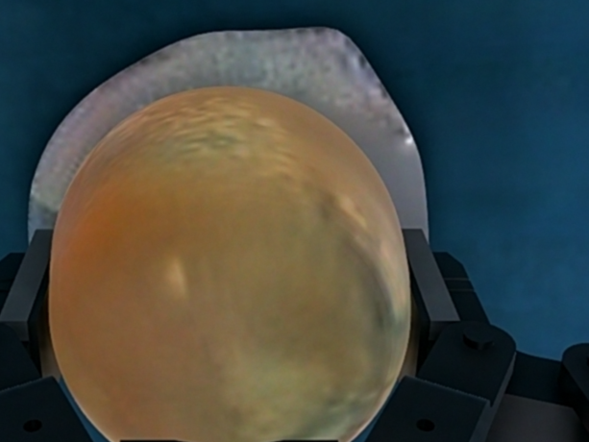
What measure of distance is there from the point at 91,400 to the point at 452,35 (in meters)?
0.110

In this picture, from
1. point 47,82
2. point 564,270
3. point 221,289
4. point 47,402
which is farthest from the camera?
point 564,270

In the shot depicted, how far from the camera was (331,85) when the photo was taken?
0.607 ft

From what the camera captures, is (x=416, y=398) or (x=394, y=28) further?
(x=394, y=28)

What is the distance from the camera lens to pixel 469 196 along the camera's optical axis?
0.211 meters

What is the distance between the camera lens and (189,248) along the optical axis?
142 millimetres

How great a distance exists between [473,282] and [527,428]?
0.076 metres

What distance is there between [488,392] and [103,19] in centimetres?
11.3

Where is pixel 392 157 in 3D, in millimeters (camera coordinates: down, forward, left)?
(-14, 192, -21)

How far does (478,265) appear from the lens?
218 mm

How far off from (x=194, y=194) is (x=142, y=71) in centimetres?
4.8

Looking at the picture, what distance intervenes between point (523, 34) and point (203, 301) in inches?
4.01

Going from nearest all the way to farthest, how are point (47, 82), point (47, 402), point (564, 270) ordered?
point (47, 402)
point (47, 82)
point (564, 270)

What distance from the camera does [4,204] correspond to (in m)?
0.203

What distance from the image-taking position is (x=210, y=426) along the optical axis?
15.0 centimetres

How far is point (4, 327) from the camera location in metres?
0.146

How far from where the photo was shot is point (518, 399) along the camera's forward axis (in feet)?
0.472

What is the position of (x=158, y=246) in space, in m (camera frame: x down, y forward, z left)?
(0.004, 0.143, 0.022)

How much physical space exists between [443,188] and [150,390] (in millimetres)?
93

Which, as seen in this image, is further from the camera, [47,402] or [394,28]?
[394,28]

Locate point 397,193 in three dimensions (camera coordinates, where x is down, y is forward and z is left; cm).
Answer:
(-0.6, 19.5, -2.2)

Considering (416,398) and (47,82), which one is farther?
(47,82)

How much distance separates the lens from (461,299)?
169mm
